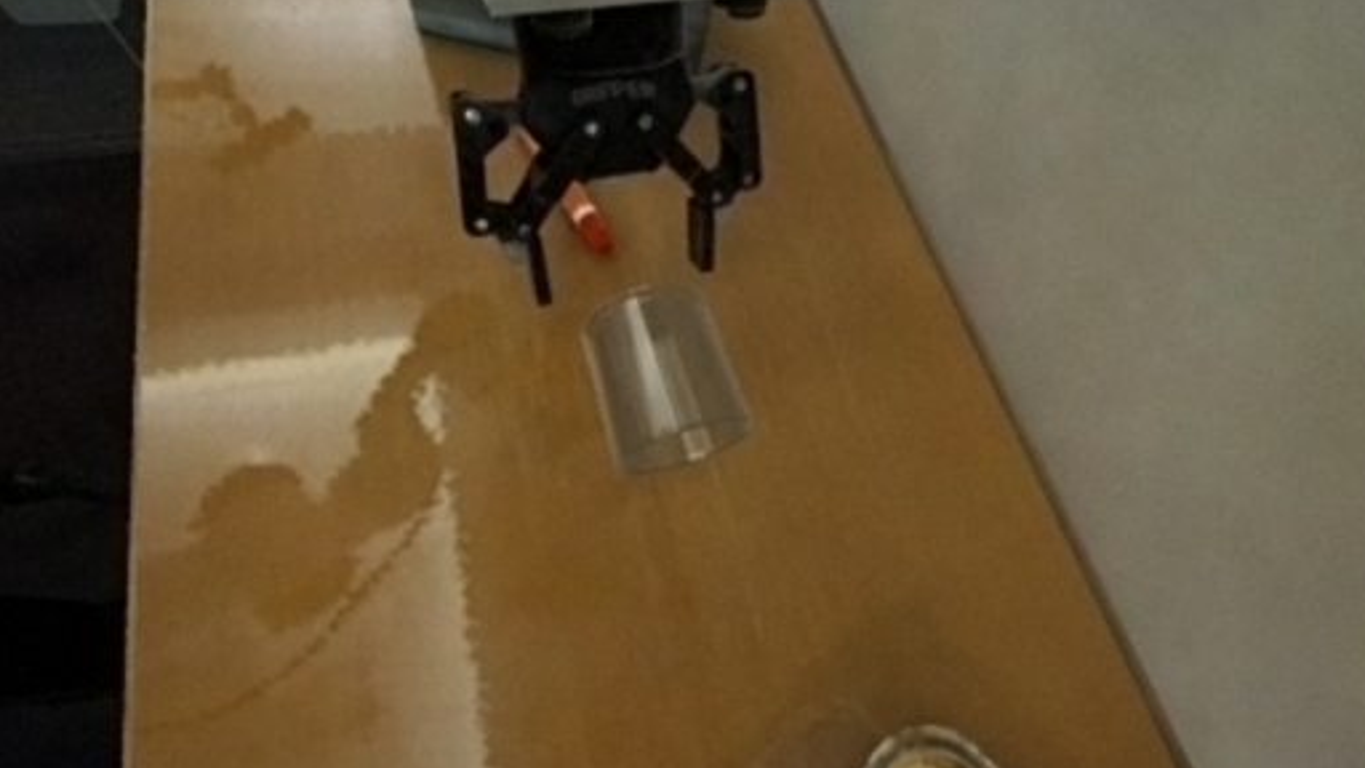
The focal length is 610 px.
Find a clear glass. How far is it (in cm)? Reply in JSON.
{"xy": [662, 425], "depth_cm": 30.3}
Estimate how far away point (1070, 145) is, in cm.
37.4
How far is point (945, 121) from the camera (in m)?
0.470
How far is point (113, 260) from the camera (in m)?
1.181
